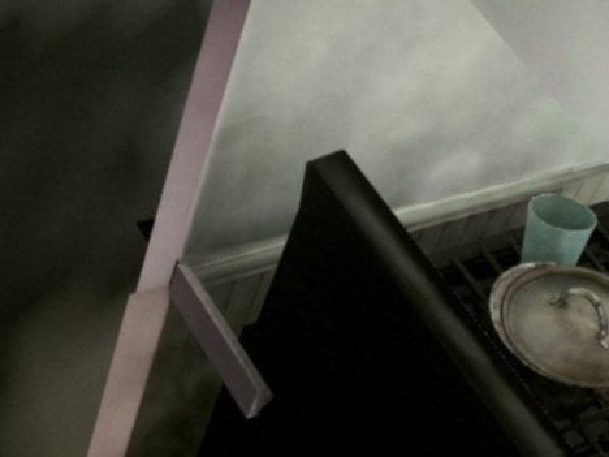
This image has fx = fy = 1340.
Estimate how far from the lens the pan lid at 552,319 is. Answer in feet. 5.2 feet
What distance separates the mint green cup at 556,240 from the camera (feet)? 5.5 feet
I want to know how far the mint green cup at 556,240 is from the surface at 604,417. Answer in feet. 0.7 feet
